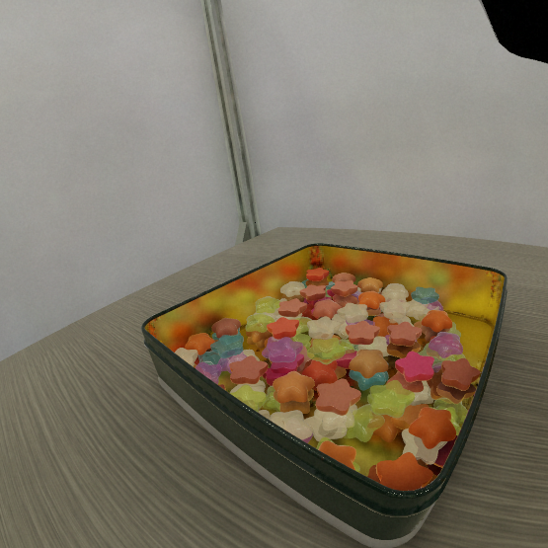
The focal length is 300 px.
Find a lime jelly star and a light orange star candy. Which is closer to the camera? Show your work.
Lime jelly star: at (323, 347), depth ≈ 15.6 cm
Light orange star candy: at (297, 392), depth ≈ 13.0 cm
Comparison: 13.0 < 15.6
Closer to the camera: light orange star candy
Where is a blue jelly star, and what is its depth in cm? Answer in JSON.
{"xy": [222, 346], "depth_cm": 17.3}
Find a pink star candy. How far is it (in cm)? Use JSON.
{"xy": [400, 336], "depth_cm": 15.0}
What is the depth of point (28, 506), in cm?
9.0
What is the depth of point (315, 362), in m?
0.156
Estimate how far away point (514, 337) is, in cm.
14.7
